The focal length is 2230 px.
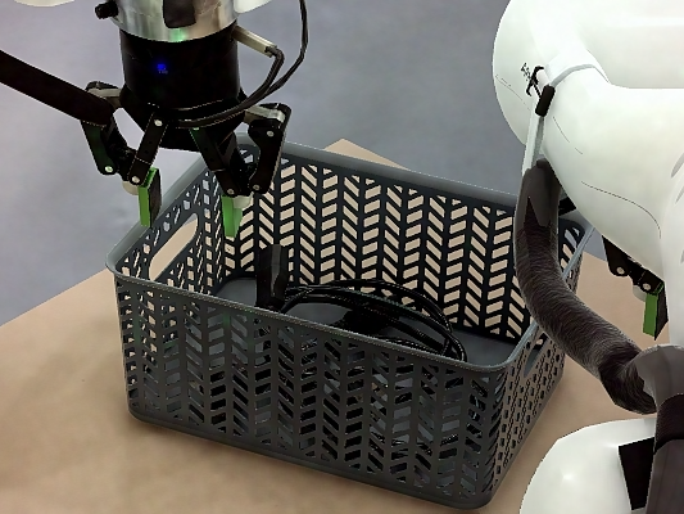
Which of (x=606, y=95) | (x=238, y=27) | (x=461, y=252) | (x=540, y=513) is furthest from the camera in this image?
(x=461, y=252)

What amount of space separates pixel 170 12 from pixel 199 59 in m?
0.049

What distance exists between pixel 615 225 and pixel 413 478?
23.17 inches

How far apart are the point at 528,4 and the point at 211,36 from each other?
0.301 m

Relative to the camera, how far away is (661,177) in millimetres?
954

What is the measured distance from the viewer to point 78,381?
1671 mm

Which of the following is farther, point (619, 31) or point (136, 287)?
point (136, 287)

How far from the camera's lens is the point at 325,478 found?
158.0cm

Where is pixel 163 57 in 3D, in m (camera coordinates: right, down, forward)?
(-0.111, -0.124, 1.385)

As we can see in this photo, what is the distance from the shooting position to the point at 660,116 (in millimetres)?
976

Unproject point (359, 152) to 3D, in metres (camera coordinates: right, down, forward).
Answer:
(0.016, -0.093, 1.982)

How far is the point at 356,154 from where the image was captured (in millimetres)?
1978

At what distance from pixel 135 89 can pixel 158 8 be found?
3.18 inches

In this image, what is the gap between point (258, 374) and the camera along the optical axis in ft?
5.287

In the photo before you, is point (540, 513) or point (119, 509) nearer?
point (540, 513)

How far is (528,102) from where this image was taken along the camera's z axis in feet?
3.664

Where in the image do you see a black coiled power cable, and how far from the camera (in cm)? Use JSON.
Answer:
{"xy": [277, 278], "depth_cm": 165.2}

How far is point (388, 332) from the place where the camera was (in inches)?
68.00

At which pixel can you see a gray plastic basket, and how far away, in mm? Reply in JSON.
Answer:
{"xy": [467, 468], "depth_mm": 1584}
